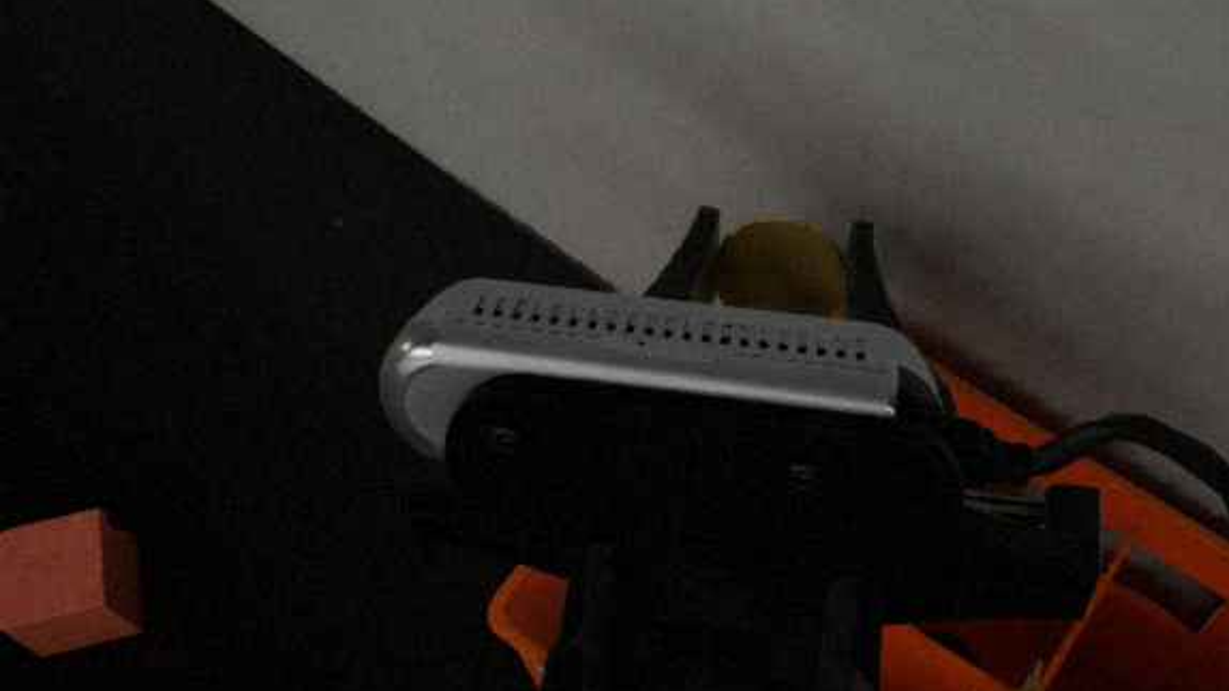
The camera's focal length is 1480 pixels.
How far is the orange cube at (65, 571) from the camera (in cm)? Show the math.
Real size ~ 4.8 cm
Opposite edges: (53, 518), (83, 646)
Size in pixels = sqrt((83 - 53)**2 + (646 - 518)**2) = 131 px
Distance = focal length * real size / size in pixels = 1480 * 4.8 / 131 = 54.2 cm
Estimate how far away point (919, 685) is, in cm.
42.1
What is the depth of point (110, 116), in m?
0.65
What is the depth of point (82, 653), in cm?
51.9
